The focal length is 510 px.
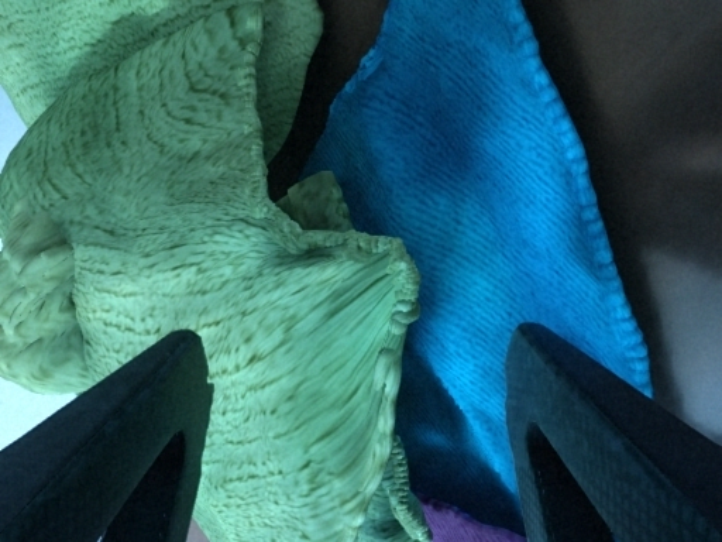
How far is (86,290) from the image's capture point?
13.3 cm

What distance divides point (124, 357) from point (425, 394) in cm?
8.2

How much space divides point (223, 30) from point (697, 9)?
9.3cm

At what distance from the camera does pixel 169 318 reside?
0.12 metres

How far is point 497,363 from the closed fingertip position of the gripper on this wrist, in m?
0.04

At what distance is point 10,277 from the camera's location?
13.2 cm

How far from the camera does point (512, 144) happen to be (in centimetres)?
9.7

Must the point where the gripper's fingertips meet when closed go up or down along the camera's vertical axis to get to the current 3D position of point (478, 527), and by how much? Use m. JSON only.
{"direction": "down", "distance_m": 0.047}

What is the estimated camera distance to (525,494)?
0.08m

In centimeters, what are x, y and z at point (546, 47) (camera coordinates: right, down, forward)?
(3.3, -4.0, 9.2)

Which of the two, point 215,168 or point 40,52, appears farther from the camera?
point 40,52

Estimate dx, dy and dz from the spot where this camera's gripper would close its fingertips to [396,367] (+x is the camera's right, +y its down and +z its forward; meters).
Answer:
(0.007, 0.003, 0.003)

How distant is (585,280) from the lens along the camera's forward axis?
95mm

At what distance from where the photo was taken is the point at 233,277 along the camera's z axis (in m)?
0.10

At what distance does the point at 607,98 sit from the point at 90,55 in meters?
0.14

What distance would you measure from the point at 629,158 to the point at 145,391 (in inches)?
3.31

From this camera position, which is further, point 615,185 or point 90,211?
point 90,211

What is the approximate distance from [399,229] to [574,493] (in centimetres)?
6.6

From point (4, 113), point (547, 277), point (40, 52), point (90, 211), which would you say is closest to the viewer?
point (547, 277)

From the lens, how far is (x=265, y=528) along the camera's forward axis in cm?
13.8

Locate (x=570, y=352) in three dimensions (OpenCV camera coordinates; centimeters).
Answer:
(2.8, 1.1, 6.9)

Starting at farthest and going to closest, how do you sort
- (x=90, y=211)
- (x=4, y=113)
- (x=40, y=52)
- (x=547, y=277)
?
(x=4, y=113), (x=40, y=52), (x=90, y=211), (x=547, y=277)

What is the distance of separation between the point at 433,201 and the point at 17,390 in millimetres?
744

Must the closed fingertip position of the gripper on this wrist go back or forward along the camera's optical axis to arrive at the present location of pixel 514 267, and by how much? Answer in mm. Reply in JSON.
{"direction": "forward", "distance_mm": 23}

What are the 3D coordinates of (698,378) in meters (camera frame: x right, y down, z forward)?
(0.061, 0.020, 0.093)

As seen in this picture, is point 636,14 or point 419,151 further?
point 419,151

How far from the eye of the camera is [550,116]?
0.09 meters
